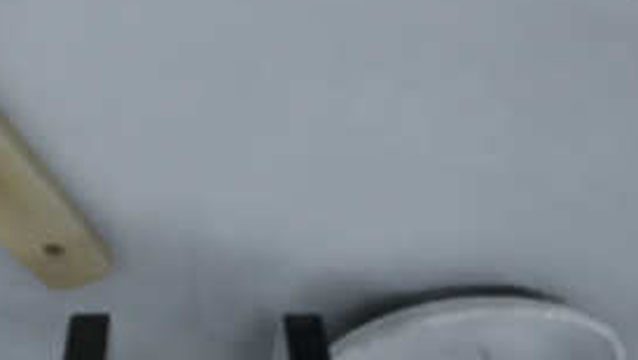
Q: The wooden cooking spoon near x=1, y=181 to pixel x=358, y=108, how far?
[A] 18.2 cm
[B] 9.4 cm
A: B
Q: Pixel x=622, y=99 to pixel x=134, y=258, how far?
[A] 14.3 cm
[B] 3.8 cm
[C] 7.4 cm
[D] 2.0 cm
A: A
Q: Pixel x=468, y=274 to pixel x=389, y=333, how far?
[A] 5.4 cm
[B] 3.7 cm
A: B
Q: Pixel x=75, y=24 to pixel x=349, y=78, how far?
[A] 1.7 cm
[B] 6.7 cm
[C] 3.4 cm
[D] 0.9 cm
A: B
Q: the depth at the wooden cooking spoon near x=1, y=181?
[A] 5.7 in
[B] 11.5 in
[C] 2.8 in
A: A
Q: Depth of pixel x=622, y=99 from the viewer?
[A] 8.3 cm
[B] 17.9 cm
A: B
